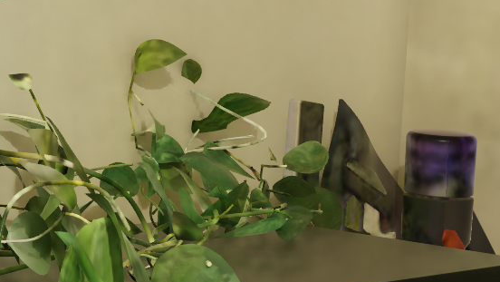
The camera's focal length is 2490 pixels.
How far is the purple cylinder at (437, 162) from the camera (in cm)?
284.6
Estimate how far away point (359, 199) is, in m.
2.916
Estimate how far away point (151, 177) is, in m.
2.332
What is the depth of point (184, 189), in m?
2.441
